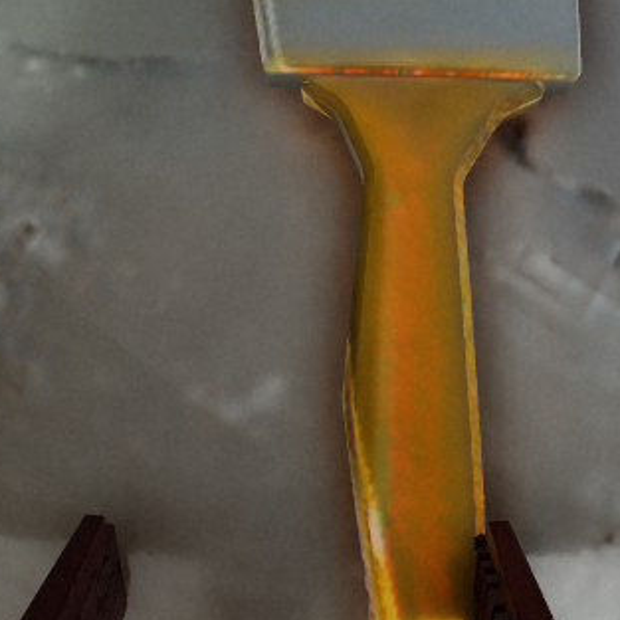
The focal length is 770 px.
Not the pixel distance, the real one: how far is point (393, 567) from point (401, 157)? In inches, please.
Roughly 3.0in

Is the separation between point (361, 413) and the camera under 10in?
Yes

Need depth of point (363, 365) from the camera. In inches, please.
Roughly 5.4in

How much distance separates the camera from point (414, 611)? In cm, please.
Roughly 13.3cm

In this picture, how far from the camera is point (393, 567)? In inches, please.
Roughly 5.3in

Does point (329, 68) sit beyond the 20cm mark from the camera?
No

